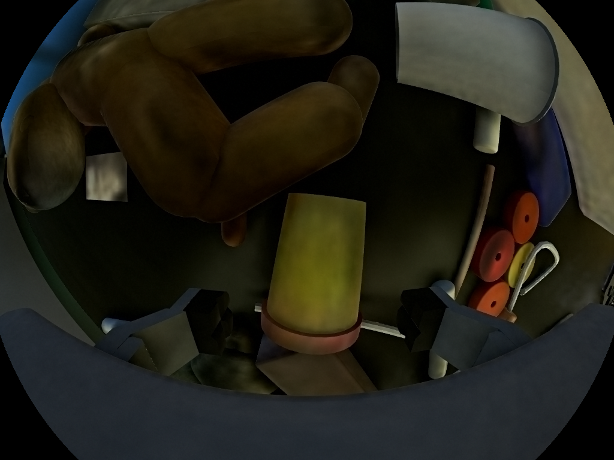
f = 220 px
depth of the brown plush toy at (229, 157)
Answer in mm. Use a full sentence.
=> The brown plush toy at (229, 157) sits 68 mm from the camera.
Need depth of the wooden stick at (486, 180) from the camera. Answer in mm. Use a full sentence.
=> Measured from the camera, the wooden stick at (486, 180) is 99 mm away.
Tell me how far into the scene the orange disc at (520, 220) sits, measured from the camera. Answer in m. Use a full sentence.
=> The orange disc at (520, 220) appears at a camera distance of 0.098 m.
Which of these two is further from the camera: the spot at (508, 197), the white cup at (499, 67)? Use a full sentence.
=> As for the spot at (508, 197) and the white cup at (499, 67), the farther away is the spot at (508, 197).
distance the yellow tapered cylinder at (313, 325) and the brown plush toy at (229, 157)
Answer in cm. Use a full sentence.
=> The distance from the yellow tapered cylinder at (313, 325) to the brown plush toy at (229, 157) is 6.6 cm.
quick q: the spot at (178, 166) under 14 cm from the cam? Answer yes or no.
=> yes
